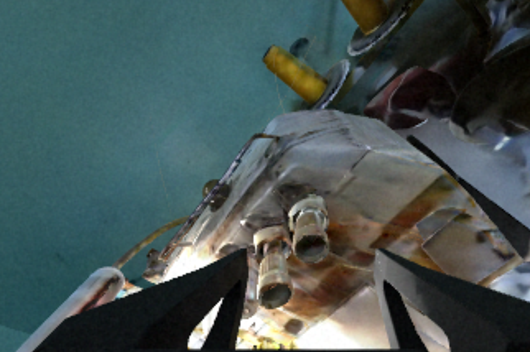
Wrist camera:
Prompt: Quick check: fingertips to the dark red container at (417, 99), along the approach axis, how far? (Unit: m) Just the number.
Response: 0.306

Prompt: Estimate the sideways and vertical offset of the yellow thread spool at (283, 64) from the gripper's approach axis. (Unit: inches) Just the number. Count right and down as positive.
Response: -1.2, -3.7

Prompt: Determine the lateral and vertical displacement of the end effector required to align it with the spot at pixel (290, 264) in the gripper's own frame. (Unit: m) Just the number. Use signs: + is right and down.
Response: -0.012, 0.042

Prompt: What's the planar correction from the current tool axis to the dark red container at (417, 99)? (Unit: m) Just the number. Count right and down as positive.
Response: 0.154, -0.050

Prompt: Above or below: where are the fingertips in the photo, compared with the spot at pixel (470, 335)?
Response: above

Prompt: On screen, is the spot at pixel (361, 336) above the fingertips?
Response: no

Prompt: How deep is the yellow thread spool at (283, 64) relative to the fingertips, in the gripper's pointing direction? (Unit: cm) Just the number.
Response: 32.7

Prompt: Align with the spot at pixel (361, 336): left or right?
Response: right

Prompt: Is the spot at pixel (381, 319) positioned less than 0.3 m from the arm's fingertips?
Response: yes

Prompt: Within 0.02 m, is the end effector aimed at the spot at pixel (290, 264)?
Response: no

